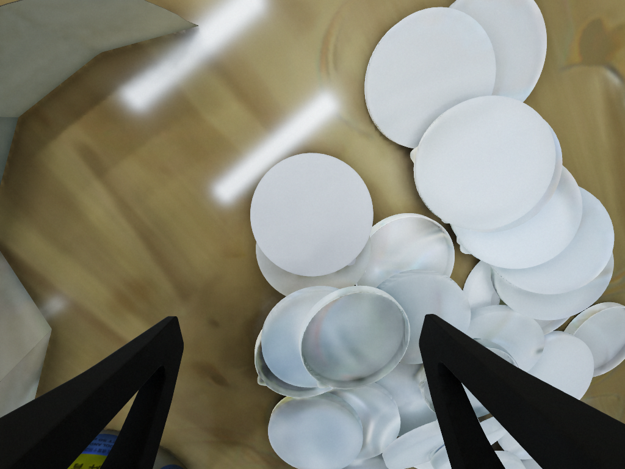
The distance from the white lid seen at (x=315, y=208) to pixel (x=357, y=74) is 0.061 meters.
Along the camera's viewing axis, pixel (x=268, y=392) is 0.188 meters out.
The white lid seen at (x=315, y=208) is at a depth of 0.144 meters.
